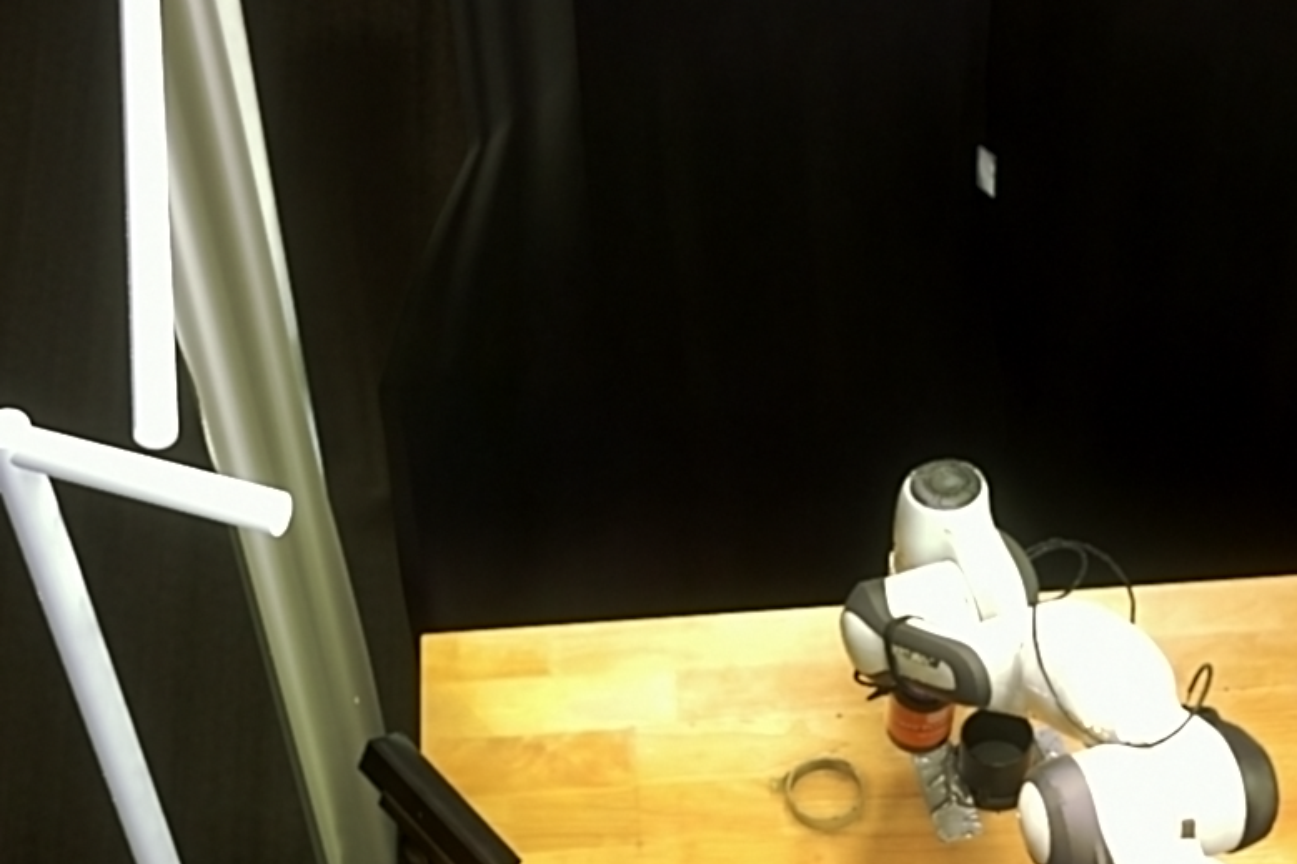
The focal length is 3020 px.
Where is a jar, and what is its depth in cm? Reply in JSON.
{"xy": [901, 724], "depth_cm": 308.3}
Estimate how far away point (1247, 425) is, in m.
3.535
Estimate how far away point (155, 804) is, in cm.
220.7
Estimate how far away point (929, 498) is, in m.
2.764
